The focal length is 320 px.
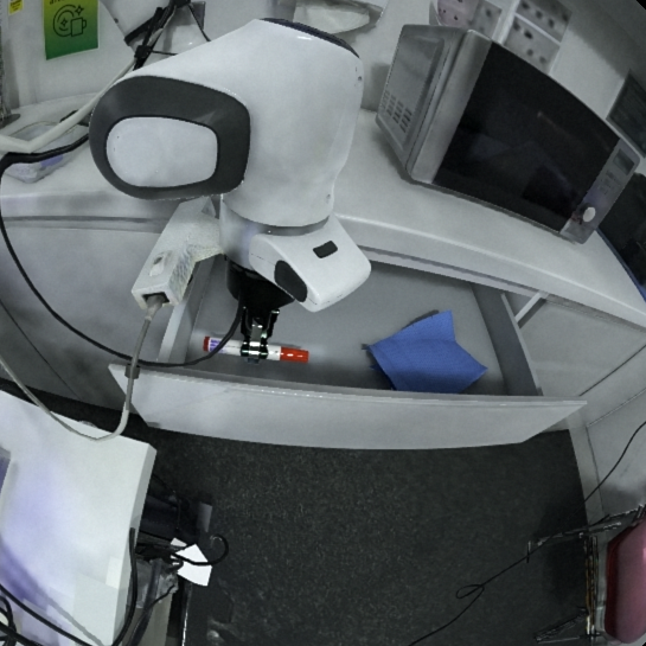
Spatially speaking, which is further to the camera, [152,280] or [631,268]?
[631,268]

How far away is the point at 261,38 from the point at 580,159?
0.547 metres

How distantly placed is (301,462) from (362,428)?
2.547ft

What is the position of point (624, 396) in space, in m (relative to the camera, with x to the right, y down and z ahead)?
(1.341, 0.317, 0.941)

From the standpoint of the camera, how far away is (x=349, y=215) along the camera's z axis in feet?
1.138

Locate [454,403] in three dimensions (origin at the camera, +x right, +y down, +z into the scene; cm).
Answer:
(13.4, 8.1, 29.9)

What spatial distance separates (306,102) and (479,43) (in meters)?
0.328

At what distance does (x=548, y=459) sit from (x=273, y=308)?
1645 millimetres

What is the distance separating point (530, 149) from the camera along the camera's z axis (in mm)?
371

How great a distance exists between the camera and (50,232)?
32.5 centimetres

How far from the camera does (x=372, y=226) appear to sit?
35.5 centimetres

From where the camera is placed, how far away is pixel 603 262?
551 mm

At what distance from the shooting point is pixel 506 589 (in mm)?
804

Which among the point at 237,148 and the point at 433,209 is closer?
the point at 237,148

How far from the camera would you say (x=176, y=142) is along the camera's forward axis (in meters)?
0.140

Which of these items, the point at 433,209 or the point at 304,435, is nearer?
the point at 304,435

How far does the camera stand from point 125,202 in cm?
30.7
